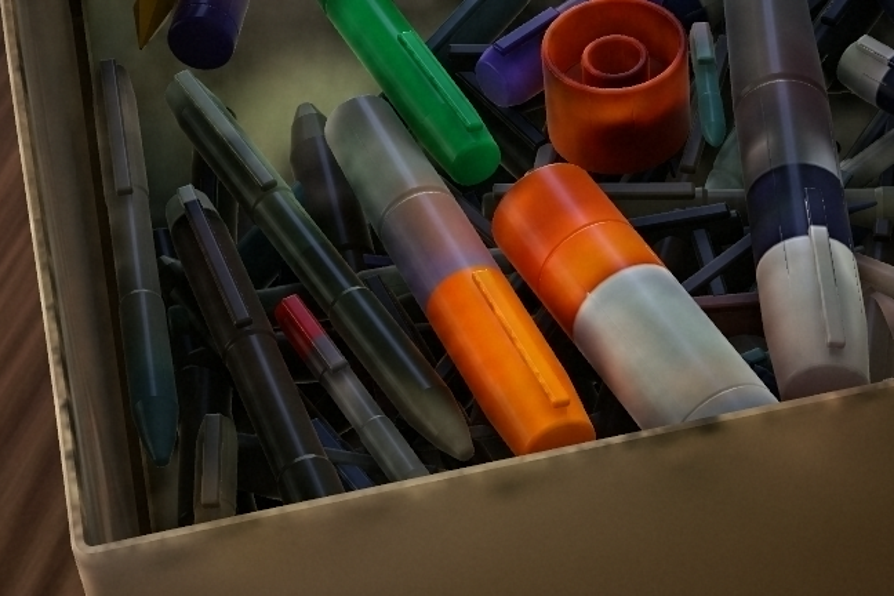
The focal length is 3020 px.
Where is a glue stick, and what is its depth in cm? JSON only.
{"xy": [616, 335], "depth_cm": 49.2}
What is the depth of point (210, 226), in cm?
52.6
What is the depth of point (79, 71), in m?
0.627
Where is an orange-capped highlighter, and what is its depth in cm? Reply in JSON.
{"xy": [367, 160], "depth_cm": 53.2}
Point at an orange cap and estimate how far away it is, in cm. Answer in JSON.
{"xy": [591, 93], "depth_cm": 52.7}
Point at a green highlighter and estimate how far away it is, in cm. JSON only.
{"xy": [442, 130], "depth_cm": 54.0}
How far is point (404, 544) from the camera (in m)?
0.416
